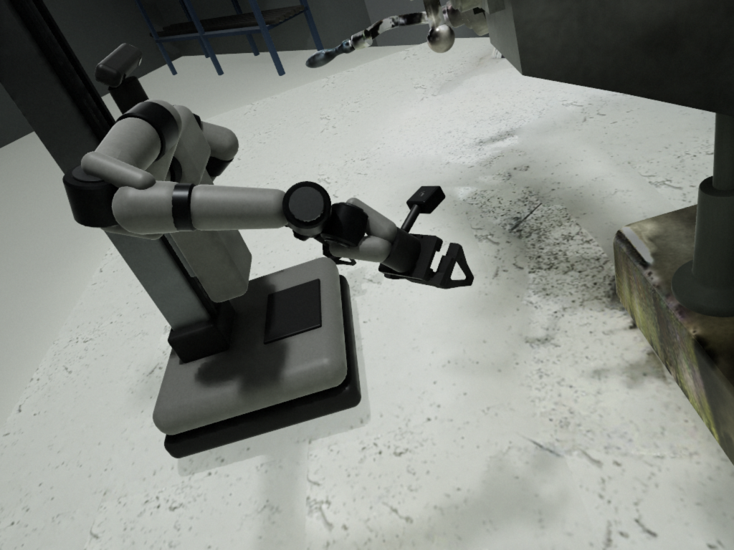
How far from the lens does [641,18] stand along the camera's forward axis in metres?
0.718

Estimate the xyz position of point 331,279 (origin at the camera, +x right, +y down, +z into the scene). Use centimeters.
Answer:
(-9.6, 1.3, 152.0)

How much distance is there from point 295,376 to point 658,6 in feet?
3.107

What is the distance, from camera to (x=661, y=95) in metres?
0.778

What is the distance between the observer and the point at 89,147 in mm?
1104

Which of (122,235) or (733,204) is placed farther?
(122,235)

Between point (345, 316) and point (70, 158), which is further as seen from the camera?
point (345, 316)

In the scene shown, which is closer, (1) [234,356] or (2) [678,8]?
(2) [678,8]

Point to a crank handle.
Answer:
(350,44)

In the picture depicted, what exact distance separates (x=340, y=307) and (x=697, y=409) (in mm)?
815

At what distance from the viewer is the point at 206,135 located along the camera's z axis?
1.306 m

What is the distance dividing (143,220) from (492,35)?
58.5 centimetres

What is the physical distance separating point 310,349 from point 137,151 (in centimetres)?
61.0

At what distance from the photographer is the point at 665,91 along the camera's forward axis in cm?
77.5

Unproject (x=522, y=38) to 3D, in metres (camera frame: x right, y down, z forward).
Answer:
(0.199, -0.304, 0.724)

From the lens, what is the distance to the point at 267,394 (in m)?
1.268

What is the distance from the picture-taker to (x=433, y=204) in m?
0.817

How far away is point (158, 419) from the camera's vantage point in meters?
1.295
